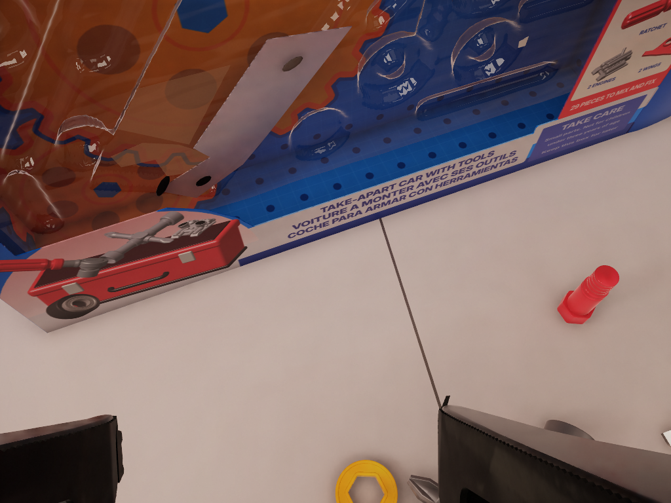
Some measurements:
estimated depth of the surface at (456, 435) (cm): 9
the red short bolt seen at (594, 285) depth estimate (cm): 31
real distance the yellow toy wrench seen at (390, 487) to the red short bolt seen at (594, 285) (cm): 16
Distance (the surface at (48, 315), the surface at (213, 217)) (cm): 12
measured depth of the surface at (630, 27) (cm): 31
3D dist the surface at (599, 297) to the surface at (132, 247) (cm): 27
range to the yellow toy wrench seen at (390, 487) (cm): 30
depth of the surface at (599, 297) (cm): 32
